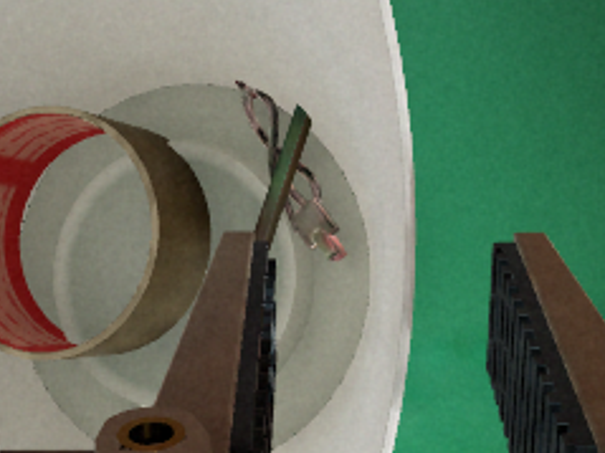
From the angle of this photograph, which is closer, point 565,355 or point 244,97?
point 565,355

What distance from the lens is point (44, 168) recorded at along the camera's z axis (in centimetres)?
45.9

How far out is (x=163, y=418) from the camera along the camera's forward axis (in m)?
0.114

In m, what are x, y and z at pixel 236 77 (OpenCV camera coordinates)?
(-0.022, -0.050, 0.429)

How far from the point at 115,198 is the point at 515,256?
0.960 ft

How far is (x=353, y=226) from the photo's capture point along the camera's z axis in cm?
42.3

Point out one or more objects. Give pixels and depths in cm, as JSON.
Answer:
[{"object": "thin green stick", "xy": [272, 203], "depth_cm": 41.6}, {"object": "small cable connector", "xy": [322, 231], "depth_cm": 41.5}]

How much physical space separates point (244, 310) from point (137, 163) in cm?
25.1

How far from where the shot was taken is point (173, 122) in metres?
0.447

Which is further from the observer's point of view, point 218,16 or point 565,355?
point 218,16

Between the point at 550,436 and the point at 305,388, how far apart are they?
0.977ft

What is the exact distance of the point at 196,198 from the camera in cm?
42.3

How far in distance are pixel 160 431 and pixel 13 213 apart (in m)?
0.355

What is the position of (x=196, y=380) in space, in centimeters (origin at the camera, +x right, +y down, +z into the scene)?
(-1.1, 1.6, 13.2)

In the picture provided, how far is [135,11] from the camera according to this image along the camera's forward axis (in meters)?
0.401

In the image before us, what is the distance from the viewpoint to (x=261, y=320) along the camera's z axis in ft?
0.493

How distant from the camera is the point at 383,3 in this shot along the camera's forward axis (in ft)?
0.579
